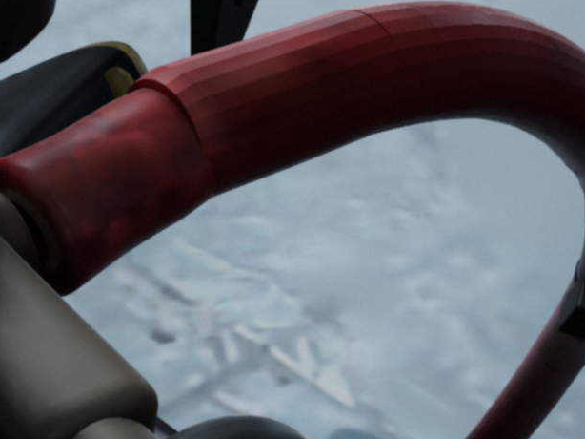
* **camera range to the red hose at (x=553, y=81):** 24.6 centimetres.
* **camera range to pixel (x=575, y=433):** 89.7 centimetres.
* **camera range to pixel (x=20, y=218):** 17.3 centimetres.
